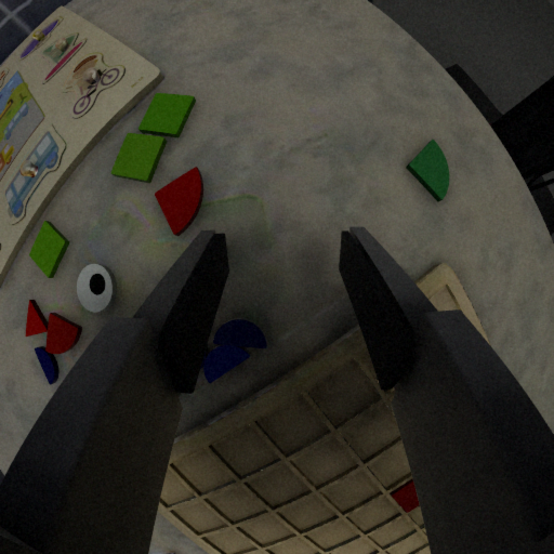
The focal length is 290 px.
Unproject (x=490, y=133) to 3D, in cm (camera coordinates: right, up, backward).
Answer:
(13.4, 9.0, -12.7)

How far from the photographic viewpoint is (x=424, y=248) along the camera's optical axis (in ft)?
0.421

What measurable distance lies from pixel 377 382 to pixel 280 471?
0.226ft

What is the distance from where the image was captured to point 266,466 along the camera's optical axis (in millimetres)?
123

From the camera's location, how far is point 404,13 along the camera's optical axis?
0.867 meters

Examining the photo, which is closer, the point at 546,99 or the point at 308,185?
the point at 308,185

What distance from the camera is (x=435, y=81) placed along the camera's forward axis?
0.129 metres

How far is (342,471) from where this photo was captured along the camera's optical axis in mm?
124

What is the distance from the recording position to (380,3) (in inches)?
34.26

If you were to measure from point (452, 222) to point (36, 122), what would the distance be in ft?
0.892

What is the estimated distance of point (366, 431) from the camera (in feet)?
0.408

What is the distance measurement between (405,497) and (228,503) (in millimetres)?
102

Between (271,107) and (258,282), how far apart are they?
9.1 centimetres

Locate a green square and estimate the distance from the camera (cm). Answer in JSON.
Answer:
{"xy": [144, 158], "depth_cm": 12.7}

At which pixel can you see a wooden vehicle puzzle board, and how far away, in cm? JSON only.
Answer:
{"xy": [24, 100], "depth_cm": 12.9}

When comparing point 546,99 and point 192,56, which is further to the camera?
point 546,99

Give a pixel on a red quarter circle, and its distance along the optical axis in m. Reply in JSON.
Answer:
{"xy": [181, 202], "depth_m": 0.126}

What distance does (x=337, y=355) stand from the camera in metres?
0.122

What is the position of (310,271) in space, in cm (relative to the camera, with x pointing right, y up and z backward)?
(1.5, 0.3, -13.0)
